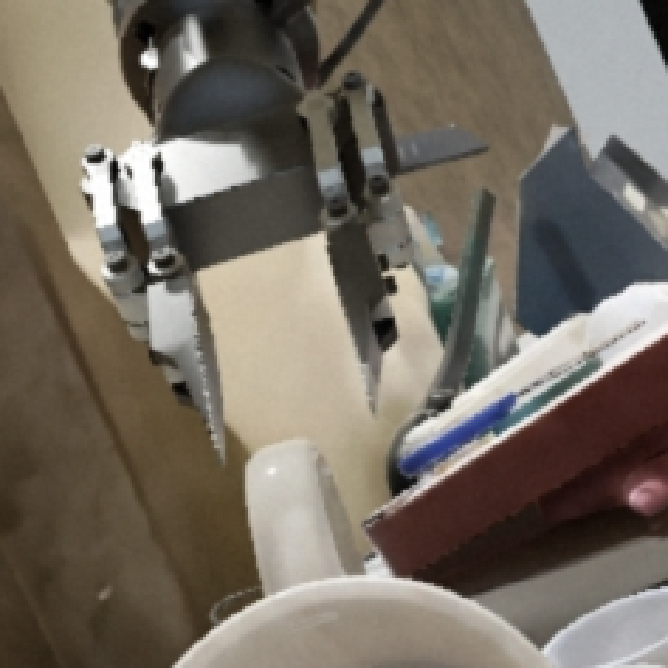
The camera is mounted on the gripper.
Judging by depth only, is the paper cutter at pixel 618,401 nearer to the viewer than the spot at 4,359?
Yes
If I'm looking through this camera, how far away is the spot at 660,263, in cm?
Roughly 143.5 centimetres
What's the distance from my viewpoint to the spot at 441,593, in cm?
Roughly 20.5 centimetres
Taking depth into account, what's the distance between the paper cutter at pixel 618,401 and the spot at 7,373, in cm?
Roughly 60.7 centimetres
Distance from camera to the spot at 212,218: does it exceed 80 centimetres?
No
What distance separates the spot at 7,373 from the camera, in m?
Roughly 1.069 metres
